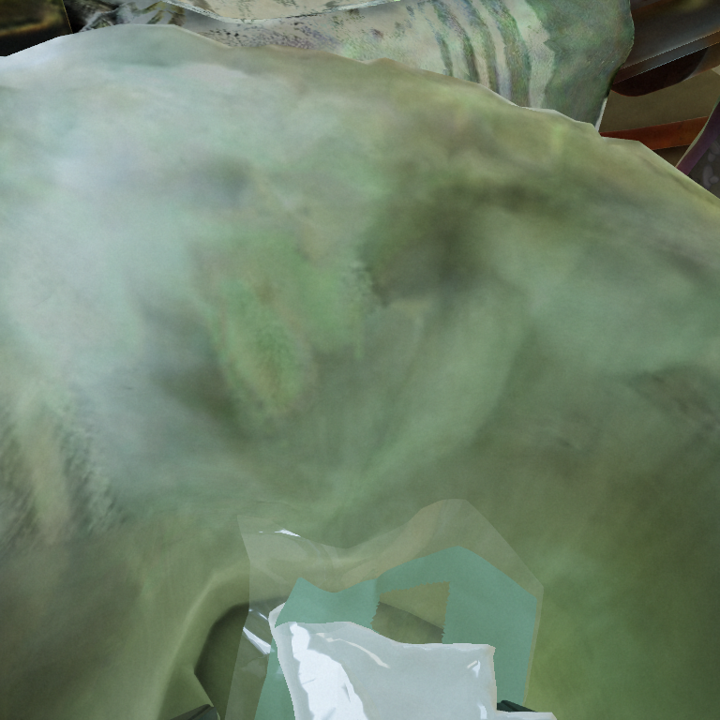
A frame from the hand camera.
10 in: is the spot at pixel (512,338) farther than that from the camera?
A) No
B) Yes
A
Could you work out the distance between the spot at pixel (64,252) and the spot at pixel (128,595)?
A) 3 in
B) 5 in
A
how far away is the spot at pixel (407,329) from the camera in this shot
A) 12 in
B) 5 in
B
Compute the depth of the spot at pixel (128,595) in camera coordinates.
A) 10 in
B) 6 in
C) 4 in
B
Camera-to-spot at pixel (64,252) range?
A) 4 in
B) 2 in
A
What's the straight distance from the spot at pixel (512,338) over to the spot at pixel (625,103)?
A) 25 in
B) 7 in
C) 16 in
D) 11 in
C
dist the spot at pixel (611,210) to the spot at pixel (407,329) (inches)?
2 in
